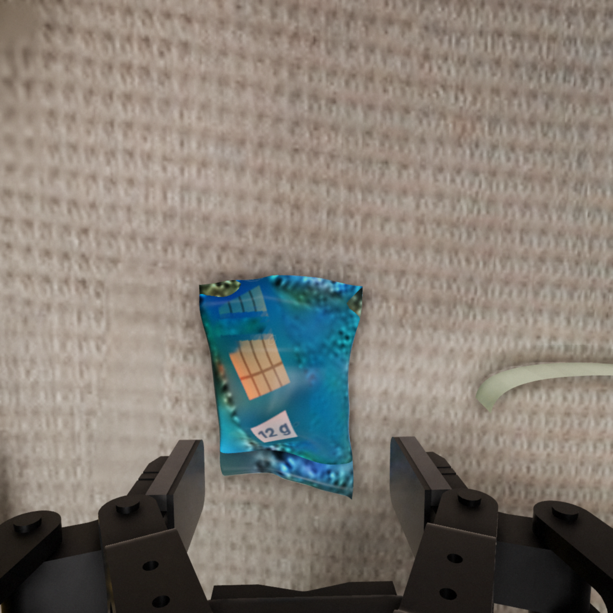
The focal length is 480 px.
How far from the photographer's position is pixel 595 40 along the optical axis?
19.7 cm

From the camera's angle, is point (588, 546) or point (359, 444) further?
point (359, 444)

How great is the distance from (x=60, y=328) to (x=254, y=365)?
8.6 centimetres

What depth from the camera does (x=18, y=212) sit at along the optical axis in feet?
0.647

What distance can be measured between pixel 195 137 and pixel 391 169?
0.082 metres

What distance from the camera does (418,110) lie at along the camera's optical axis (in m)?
0.199

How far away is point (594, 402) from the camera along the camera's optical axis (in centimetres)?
21.4

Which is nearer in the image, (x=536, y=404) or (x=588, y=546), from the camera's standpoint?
(x=588, y=546)

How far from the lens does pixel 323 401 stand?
0.191 m

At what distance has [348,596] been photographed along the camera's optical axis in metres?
0.079

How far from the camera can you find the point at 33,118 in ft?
0.635

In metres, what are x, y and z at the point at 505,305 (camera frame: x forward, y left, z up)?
(0.209, -0.086, 0.001)

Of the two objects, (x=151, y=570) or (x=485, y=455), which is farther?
(x=485, y=455)

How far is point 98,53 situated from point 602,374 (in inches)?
9.44

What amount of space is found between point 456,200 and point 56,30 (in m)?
0.175

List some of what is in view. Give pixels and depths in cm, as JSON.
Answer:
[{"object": "pale green strip", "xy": [513, 377], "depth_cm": 20.1}, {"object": "blue snack packet", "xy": [249, 330], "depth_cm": 19.1}]

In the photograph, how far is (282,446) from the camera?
20.1 centimetres

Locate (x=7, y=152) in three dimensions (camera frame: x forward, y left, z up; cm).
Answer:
(19.5, 12.1, 6.3)
